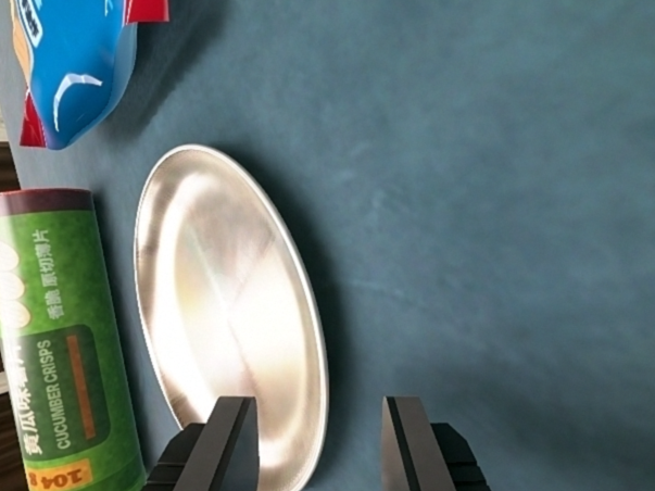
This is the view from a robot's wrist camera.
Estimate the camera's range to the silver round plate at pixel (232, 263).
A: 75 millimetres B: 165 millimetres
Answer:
B: 165 millimetres
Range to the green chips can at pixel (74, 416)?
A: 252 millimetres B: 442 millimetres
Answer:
A: 252 millimetres
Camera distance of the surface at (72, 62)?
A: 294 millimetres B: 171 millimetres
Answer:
B: 171 millimetres
